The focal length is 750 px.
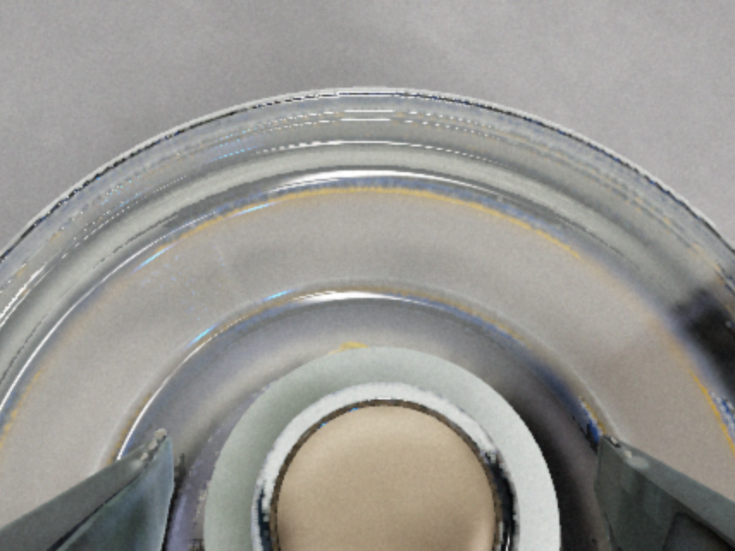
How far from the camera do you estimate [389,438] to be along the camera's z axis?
12.9 centimetres

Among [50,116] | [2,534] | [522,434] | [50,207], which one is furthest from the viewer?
[50,116]

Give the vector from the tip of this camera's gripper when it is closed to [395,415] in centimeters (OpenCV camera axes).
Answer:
(0.2, -0.9, 0.0)

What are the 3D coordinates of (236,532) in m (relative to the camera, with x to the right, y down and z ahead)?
(-0.026, 0.051, 0.149)

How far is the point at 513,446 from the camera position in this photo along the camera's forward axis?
6.13 inches

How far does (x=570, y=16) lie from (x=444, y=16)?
0.218ft

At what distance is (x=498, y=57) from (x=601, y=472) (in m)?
0.302

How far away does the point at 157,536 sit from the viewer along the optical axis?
0.118 metres

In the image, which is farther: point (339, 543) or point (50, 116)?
point (50, 116)

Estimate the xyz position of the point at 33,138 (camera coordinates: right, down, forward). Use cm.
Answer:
(-16.5, -6.8, 37.0)

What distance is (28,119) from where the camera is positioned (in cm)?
37.4

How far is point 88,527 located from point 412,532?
52mm

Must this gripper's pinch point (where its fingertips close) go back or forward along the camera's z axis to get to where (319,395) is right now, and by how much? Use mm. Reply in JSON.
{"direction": "forward", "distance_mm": 27}

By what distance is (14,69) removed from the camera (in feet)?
1.263

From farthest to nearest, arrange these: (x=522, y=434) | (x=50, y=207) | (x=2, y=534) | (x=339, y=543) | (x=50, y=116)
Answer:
1. (x=50, y=116)
2. (x=50, y=207)
3. (x=522, y=434)
4. (x=339, y=543)
5. (x=2, y=534)

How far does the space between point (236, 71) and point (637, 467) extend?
0.322 metres

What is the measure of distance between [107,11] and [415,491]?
0.357 m

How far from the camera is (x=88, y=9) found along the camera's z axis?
1.310 ft

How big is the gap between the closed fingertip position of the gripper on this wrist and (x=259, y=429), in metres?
0.036

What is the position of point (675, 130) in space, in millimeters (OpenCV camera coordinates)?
(153, -72, 376)

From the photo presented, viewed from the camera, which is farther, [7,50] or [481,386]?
[7,50]

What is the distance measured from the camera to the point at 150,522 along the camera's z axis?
0.377 ft

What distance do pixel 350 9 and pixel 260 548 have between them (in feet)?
1.095

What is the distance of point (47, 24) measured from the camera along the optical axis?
0.395m

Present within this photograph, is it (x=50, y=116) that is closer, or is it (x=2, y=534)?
(x=2, y=534)

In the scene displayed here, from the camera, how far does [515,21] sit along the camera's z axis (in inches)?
15.72

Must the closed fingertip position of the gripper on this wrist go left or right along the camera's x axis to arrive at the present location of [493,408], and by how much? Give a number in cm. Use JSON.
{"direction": "right", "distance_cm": 2.4}
